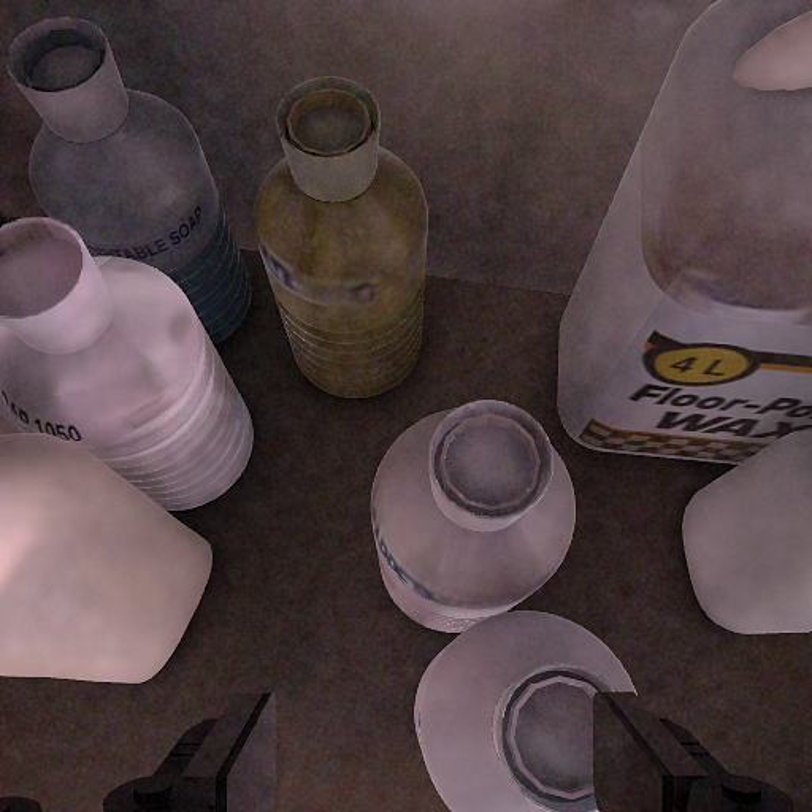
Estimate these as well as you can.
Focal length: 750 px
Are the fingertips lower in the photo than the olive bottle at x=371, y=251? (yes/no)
Yes.
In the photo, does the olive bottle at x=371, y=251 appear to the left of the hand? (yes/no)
yes
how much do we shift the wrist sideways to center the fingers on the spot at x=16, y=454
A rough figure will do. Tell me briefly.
From here, 0.13 m to the left.
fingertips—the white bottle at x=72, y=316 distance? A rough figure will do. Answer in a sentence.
It's 0.22 m.
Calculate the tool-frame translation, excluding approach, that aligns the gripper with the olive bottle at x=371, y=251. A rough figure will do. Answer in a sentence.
Go 0.02 m to the left and 0.14 m up.
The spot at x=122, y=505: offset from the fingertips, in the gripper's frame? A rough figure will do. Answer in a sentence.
The TCP reaches the spot at x=122, y=505 after a tool-frame translation of 0.12 m to the left, 0.03 m up and 0.16 m forward.
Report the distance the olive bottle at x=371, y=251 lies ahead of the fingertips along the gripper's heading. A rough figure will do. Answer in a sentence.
The olive bottle at x=371, y=251 is 0.20 m ahead.
